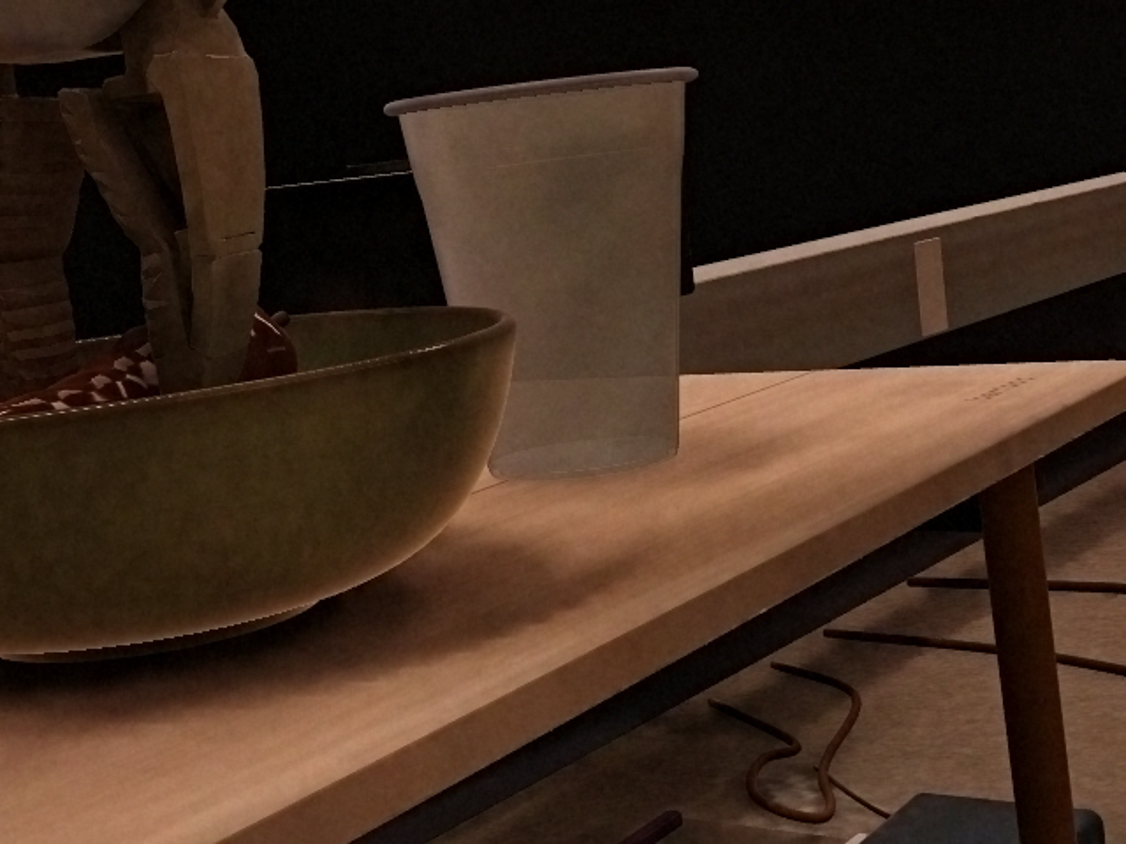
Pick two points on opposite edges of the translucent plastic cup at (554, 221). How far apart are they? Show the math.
Real size ~ 12.7 cm
Opposite edges: (539, 80), (583, 478)
Size in pixels = sqrt((583 - 539)**2 + (478 - 80)**2) = 400 px
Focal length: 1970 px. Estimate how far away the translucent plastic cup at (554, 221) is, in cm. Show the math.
Distance = focal length * real size / size in pixels = 1970 * 12.7 / 400 = 62.5 cm
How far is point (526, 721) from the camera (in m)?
0.40
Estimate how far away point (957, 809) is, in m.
1.36
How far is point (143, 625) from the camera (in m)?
0.43
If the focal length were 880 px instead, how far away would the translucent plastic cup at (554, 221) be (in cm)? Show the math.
Distance = focal length * real size / size in pixels = 880 * 12.7 / 400 = 27.9 cm
